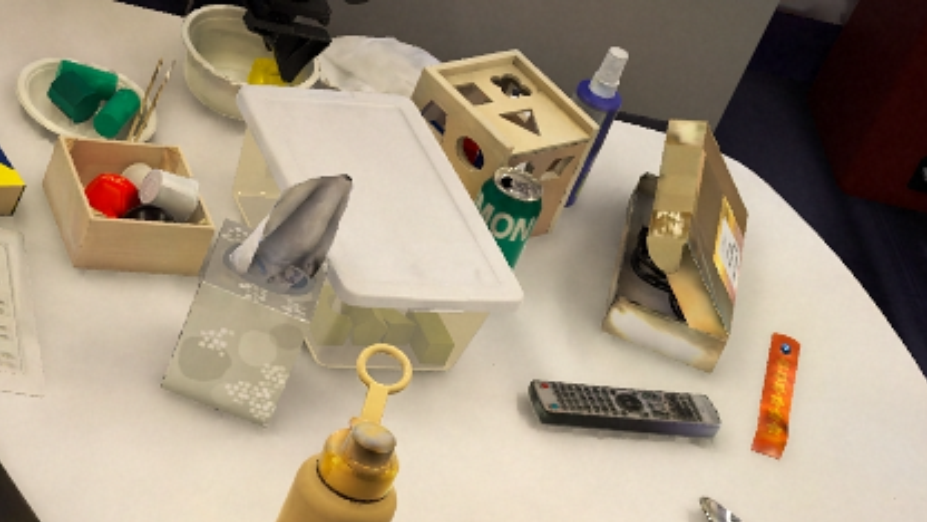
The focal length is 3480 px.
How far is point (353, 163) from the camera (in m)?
3.461
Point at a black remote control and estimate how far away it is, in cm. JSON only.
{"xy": [576, 402], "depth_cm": 344.6}
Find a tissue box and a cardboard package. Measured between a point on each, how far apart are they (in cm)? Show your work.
Tissue box: at (270, 320), depth ≈ 321.2 cm
Cardboard package: at (703, 235), depth ≈ 359.8 cm
Gap across the image ≈ 44.5 cm
Depth gap = 359.8 - 321.2 = 38.6 cm
Straight-line distance = √(gap across the image² + depth gap²) = √(44.5² + 38.6²) = 58.9 cm
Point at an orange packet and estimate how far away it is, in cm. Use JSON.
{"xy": [778, 371], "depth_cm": 364.8}
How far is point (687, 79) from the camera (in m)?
5.249
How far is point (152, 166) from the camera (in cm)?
348.7
